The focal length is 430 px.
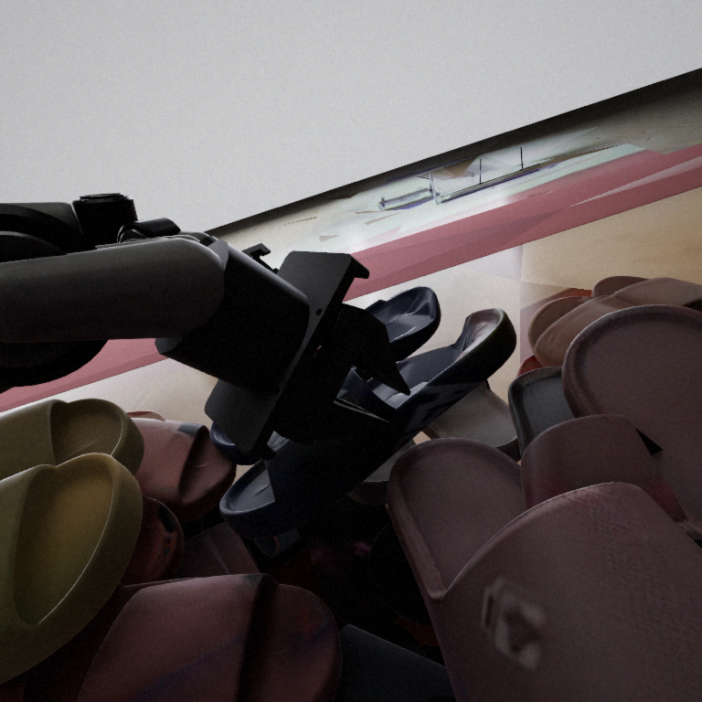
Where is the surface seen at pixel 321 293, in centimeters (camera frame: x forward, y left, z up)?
(20.0, 1.4, 2.7)

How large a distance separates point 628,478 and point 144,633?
0.822 feet

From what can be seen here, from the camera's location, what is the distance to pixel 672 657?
0.12 meters

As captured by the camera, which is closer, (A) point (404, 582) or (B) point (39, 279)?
(B) point (39, 279)

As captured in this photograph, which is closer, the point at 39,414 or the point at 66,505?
the point at 66,505

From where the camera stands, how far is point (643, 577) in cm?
13.3

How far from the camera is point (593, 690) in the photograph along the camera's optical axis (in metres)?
0.12

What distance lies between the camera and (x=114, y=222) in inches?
18.87

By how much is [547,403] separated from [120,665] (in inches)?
11.92

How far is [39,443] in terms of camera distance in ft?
0.95

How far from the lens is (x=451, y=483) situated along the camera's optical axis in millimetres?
259

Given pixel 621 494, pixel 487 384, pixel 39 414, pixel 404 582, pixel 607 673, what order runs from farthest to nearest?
pixel 487 384, pixel 404 582, pixel 39 414, pixel 621 494, pixel 607 673

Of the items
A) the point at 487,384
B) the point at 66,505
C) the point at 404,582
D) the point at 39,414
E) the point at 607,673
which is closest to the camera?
the point at 607,673

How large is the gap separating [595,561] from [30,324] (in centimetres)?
18.7

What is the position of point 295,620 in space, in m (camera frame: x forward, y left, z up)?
(0.251, 0.032, -0.158)

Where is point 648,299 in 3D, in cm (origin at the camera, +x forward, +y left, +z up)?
(44.5, -31.0, 5.4)

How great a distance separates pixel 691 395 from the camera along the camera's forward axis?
0.23 meters

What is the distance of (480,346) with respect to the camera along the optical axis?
0.30 m

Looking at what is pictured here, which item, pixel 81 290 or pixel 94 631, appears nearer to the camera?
pixel 81 290

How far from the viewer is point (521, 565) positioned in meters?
0.14

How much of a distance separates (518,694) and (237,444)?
5.33 inches

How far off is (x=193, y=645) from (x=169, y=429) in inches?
9.40

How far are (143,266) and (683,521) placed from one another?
0.693ft
